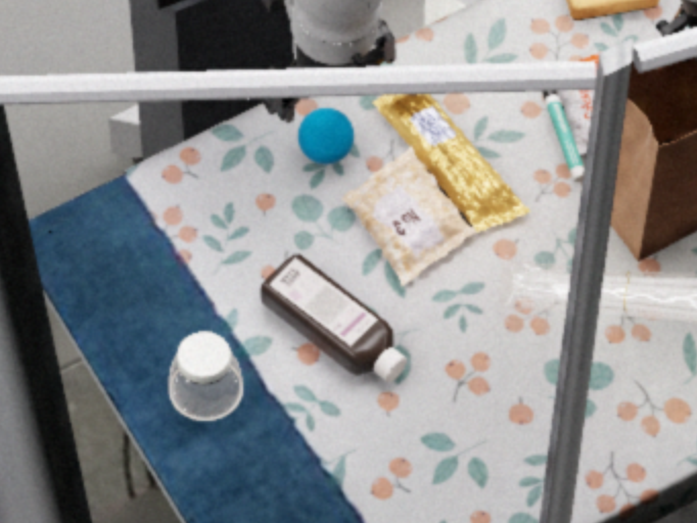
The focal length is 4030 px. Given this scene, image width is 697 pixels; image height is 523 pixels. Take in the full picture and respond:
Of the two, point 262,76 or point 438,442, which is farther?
point 438,442

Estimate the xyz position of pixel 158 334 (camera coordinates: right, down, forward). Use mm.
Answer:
(-195, 75, 4144)

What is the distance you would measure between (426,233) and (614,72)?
115.0 centimetres

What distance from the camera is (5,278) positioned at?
3.25 meters

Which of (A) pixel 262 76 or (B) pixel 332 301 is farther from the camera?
(B) pixel 332 301

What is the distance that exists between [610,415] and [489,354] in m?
0.14

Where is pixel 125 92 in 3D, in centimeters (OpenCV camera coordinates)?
(-16.8, -12.7, 303.6)

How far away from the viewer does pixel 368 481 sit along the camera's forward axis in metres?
4.05

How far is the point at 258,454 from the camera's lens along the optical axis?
406.7 cm

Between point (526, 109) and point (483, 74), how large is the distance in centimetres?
125.5

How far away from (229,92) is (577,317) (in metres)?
0.44

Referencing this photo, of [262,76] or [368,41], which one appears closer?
[262,76]

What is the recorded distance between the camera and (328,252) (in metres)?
4.20

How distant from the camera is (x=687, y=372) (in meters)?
4.12

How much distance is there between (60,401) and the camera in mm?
3470

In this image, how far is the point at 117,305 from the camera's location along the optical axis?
163.86 inches

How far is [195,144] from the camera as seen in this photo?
14.004 feet
